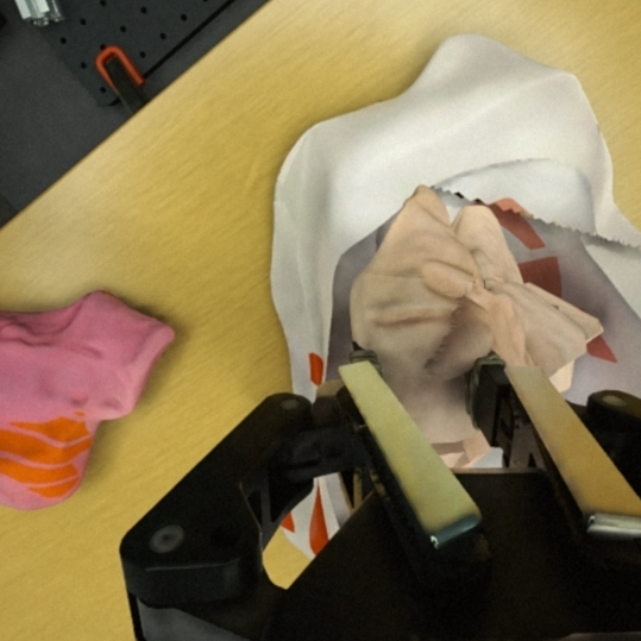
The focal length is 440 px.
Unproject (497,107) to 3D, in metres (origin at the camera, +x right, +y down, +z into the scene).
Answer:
(0.101, -0.121, 0.242)

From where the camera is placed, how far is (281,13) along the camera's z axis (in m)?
0.276

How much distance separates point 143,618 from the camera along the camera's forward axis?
0.255 ft

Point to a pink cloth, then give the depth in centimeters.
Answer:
(4,365), 31.1 centimeters

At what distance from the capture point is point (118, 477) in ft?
1.299

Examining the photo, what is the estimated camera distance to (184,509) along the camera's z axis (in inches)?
3.31

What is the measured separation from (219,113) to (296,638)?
1.002 ft

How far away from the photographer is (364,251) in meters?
0.320

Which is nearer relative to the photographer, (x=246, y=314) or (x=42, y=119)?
(x=246, y=314)

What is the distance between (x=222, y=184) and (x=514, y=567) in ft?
0.964

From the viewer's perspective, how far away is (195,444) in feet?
1.260

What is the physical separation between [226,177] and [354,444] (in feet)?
0.838

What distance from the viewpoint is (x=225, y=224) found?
321 mm

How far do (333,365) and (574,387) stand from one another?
0.559 ft

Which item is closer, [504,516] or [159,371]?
[504,516]

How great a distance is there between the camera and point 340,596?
7.0cm

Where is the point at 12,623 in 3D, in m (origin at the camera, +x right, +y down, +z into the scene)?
(-0.303, 0.297, 0.454)
